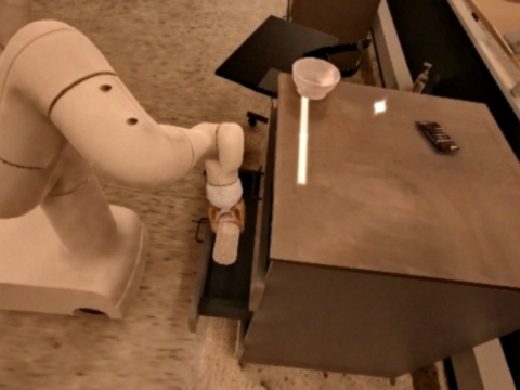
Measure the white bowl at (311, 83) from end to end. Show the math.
Actual span: about 12.8 cm
Edges: (293, 78), (340, 78)
Span in pixels = 340 - 293 = 47 px
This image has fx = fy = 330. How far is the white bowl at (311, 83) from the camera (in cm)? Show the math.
Depth = focal length * actual span / span in pixels = 330 * 12.8 / 47 = 89.9 cm
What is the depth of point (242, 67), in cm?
129.5
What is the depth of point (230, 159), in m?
0.77
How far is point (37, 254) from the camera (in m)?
1.11
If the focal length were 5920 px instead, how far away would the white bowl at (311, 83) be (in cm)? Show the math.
Depth = focal length * actual span / span in pixels = 5920 * 12.8 / 47 = 1612.3 cm
